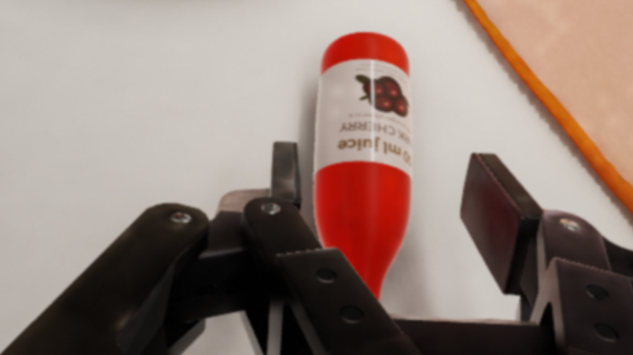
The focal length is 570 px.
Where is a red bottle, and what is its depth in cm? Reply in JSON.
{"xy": [371, 211], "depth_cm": 17.0}
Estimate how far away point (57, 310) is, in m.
0.09
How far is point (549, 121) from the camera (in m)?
0.22
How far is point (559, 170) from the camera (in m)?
0.21
